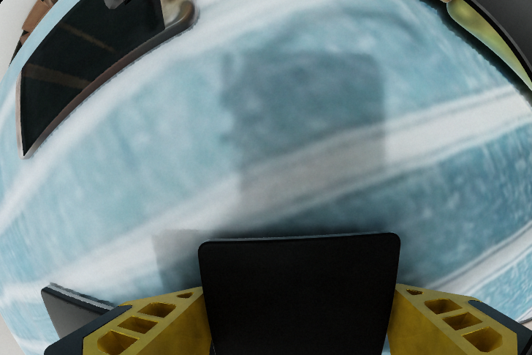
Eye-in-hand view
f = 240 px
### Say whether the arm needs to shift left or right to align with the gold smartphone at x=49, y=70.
Left

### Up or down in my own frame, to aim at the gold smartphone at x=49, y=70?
Up

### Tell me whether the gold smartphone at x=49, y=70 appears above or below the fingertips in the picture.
Above

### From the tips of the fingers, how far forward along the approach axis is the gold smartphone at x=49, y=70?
22 mm

